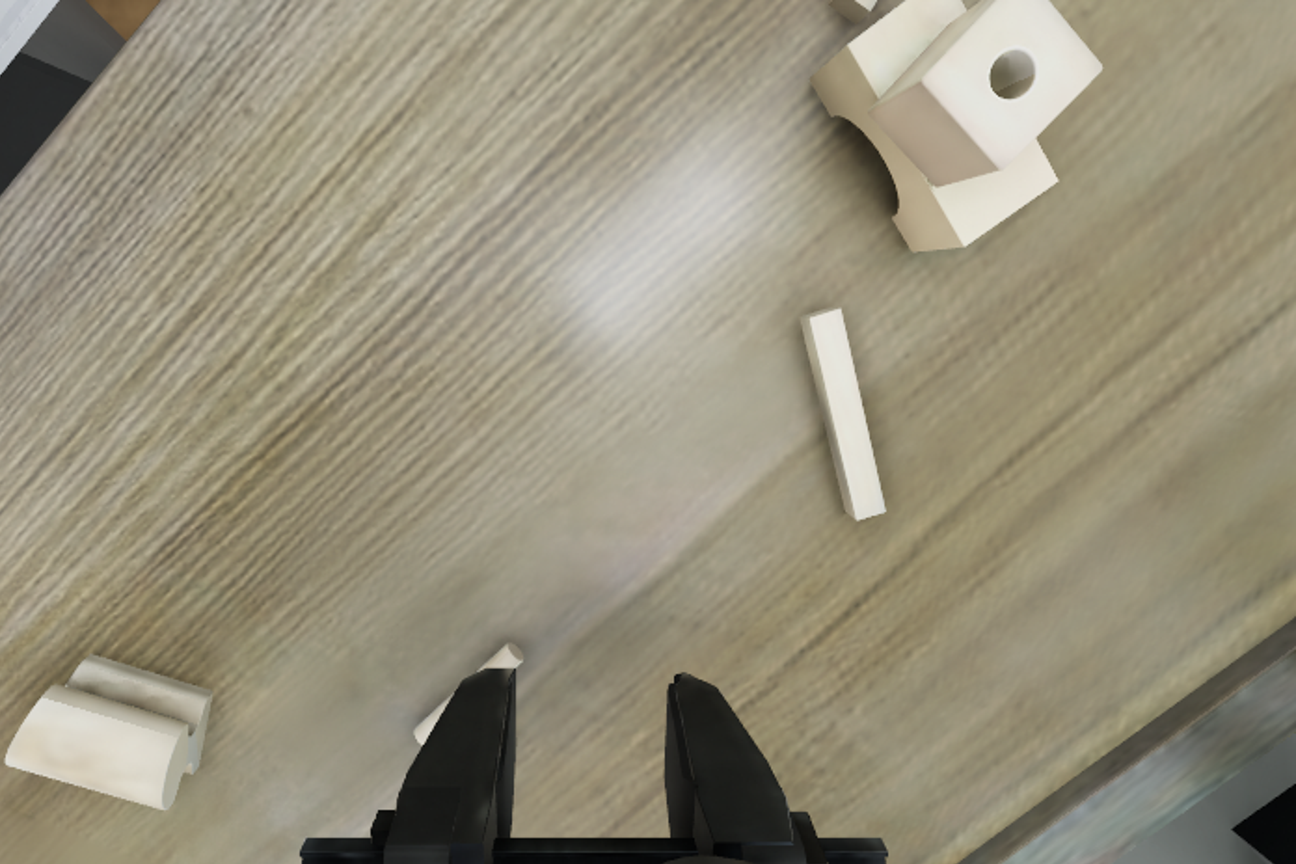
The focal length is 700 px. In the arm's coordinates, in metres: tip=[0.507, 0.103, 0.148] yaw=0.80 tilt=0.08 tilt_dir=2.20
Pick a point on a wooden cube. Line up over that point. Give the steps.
Wooden cube: pixel (952, 92)
Going straight down, the gripper lands at: (583, 564)
Offset right in the image ~ 0.081 m
Offset up in the image ~ 0.136 m
Image right, in the arm's axes = (cos(yaw), sin(yaw)) = (cos(0.80), sin(0.80)) = (0.697, 0.717)
Image up, in the arm's axes = (-sin(yaw), cos(yaw)) = (-0.717, 0.697)
Move = offset right * image right + offset up * image up = 0.081 * (0.697, 0.717) + 0.136 * (-0.717, 0.697) = (-0.041, 0.153) m
Goal = tip + move = (0.507, 0.103) + (-0.041, 0.153) = (0.466, 0.256) m
Distance to move = sqrt((-0.041)**2 + 0.153**2) = 0.158 m
Already lined up (within 0.02 m)? 0.158 >= 0.02, so no
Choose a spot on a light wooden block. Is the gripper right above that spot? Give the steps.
Light wooden block: pixel (135, 710)
Going straight down, the gripper lands at: (583, 564)
Offset right in the image ~ -0.148 m
Offset up in the image ~ -0.042 m
Image right, in the arm's axes = (cos(yaw), sin(yaw)) = (cos(0.80), sin(0.80)) = (0.697, 0.717)
Image up, in the arm's axes = (-sin(yaw), cos(yaw)) = (-0.717, 0.697)
Move = offset right * image right + offset up * image up = -0.148 * (0.697, 0.717) + (-0.042) * (-0.717, 0.697) = (-0.073, -0.135) m
Goal = tip + move = (0.507, 0.103) + (-0.073, -0.135) = (0.434, -0.032) m
Distance to move = sqrt((-0.073)**2 + (-0.135)**2) = 0.153 m
Lined up (within 0.02 m)? 0.153 >= 0.02, so no
